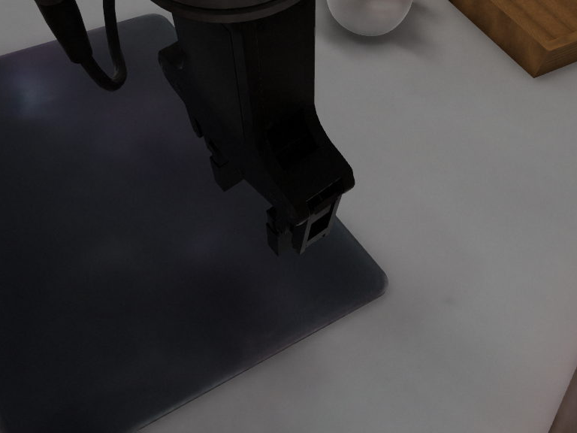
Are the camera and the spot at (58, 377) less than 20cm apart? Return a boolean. false
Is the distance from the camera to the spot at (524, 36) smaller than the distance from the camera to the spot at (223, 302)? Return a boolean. false
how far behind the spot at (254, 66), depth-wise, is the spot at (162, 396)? 13.8cm
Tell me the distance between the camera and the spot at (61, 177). 41.2cm
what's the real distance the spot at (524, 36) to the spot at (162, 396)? 36.4cm
